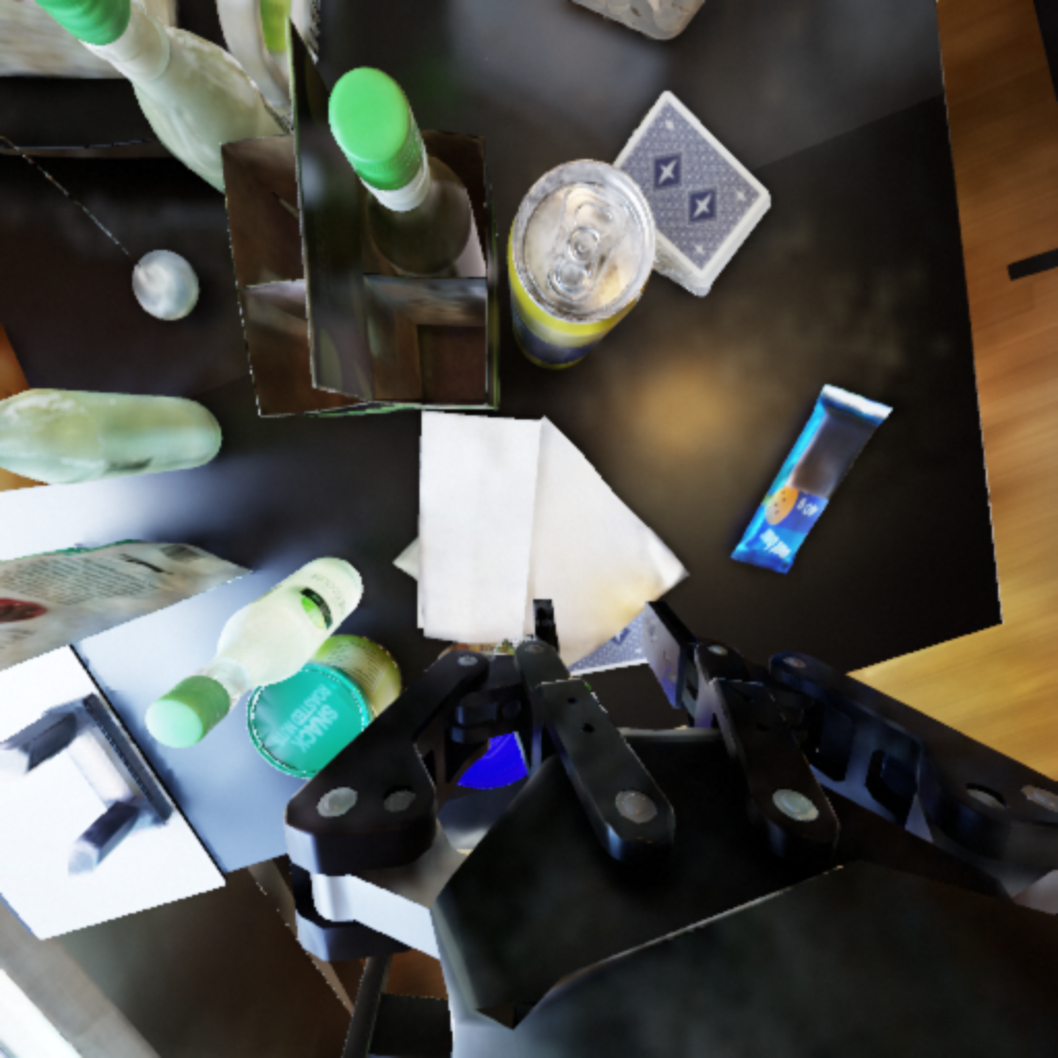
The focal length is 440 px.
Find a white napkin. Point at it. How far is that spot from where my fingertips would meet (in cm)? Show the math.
Where the fingertips would meet: pixel (597, 624), depth ≈ 17.0 cm
White napkin: pixel (476, 565), depth ≈ 33.1 cm
Forward = object depth - fingertip depth = 33.1 - 17.0 = 16.1 cm
Right of the fingertips ≈ -6.6 cm
Down from the fingertips ≈ -0.9 cm
Straight-line distance = √(forward² + right² + down²) = √(16.1² + (-6.6)² + (-0.9)²) = 17.4 cm
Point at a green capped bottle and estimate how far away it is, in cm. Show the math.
Position in the image: (222, 104)
Opposite edges: (148, 119), (229, 54)
Apparent size = √((229 - 148)² + (119 - 54)²) = 104 px
True size ≈ 4.3 cm
Depth = focal length × true size / apparent size = 440 × 4.3 / 104 = 18.2 cm
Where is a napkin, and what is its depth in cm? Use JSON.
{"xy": [571, 556], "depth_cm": 34.2}
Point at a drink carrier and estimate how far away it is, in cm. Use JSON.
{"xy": [298, 335], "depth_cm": 24.9}
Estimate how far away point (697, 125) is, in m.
0.266
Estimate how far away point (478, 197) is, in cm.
23.2
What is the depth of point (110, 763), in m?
0.378
